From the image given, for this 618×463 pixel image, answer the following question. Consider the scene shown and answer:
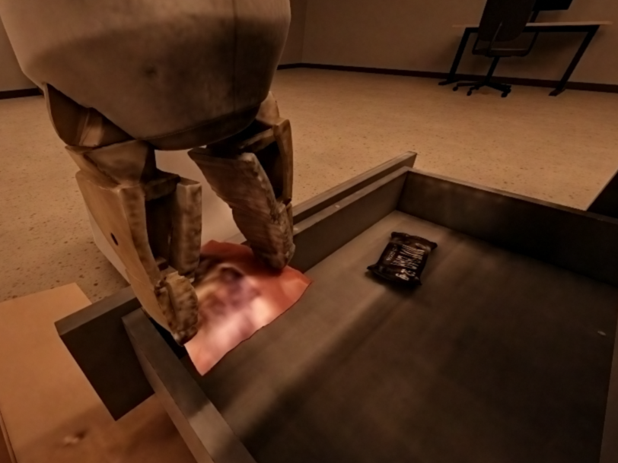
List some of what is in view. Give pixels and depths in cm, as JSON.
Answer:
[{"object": "snack bar", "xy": [409, 267], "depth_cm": 42.6}]

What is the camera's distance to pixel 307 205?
39.0 centimetres

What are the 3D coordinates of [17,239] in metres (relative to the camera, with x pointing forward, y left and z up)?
(0.884, 1.168, -0.030)

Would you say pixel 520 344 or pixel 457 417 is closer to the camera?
pixel 457 417

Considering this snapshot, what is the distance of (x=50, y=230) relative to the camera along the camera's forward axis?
3.149 ft

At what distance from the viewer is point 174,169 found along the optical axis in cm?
57.2

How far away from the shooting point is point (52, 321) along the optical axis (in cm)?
40.0

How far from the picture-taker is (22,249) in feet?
2.773

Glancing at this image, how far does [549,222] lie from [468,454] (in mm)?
356

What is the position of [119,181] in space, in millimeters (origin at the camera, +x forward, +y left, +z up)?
(81, 63, 17)

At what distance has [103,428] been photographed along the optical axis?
29.7cm

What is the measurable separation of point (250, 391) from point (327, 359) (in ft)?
0.291

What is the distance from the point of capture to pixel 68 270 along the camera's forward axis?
2.641 ft

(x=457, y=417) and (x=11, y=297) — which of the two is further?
(x=11, y=297)

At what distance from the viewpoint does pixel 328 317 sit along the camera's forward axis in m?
0.352

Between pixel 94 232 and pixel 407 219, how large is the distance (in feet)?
2.928

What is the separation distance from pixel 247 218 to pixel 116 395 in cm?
24.3

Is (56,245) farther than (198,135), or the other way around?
(56,245)
